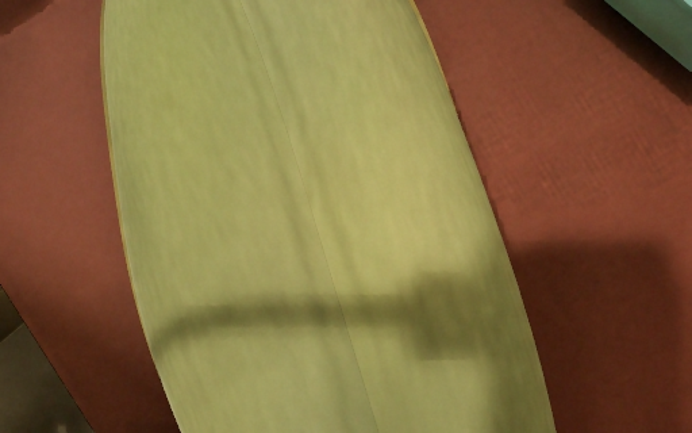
Operator: What distance separates the point at column 630, row 16 from the camera?
A) 17 centimeters
B) 29 centimeters
C) 6 centimeters
D) 10 centimeters
Robot: A
Operator: What distance separates the point at column 458, row 153 from the camera?
A) 6 centimeters
B) 13 centimeters
C) 3 centimeters
Robot: B
Operator: What distance separates the point at column 327, row 34 from the camera?
A) 8 centimeters
B) 20 centimeters
C) 5 centimeters
D) 12 centimeters
Robot: D
Operator: What distance separates the point at column 566, row 131 from the camera?
A) 18 centimeters
B) 37 centimeters
Robot: A
Operator: What distance separates the point at column 450, row 22 from the camera?
A) 18 centimeters
B) 30 centimeters
C) 50 centimeters
Robot: A
